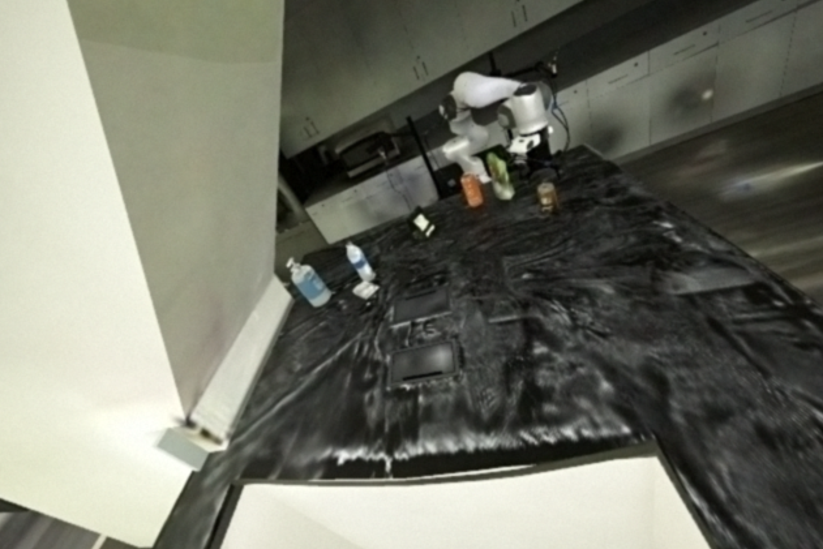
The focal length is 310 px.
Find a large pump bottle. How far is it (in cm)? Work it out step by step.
Location: (312, 288)
Opposite edges: (289, 258), (324, 303)
Span in the image = √((324 − 289)² + (303 − 258)²) = 57 px
True span ≈ 26.3 cm
Distance from the camera = focal length × true span ÷ span in the image = 310 × 26.3 ÷ 57 = 143.0 cm
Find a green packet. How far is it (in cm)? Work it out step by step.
Location: (498, 183)
Opposite edges: (492, 152), (506, 199)
Span in the image = √((506 − 492)² + (199 − 152)²) = 49 px
True span ≈ 21.7 cm
Distance from the camera = focal length × true span ÷ span in the image = 310 × 21.7 ÷ 49 = 137.3 cm
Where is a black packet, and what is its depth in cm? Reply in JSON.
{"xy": [421, 232], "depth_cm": 144.9}
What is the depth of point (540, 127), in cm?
101.1
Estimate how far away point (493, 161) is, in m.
1.383
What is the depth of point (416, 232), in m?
1.465
